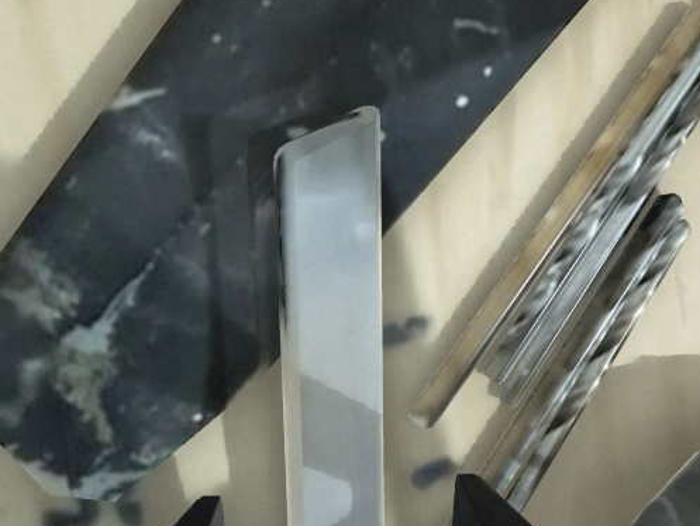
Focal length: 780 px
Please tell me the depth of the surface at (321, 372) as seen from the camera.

102 millimeters

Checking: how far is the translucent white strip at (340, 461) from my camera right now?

107 millimeters

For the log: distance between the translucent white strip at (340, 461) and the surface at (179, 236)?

38 millimeters

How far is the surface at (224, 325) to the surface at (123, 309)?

13 millimeters

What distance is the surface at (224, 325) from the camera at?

103 millimeters

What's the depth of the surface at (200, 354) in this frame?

103 millimeters

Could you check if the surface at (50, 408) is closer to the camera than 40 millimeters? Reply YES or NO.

NO

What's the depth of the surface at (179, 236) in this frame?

97 millimeters

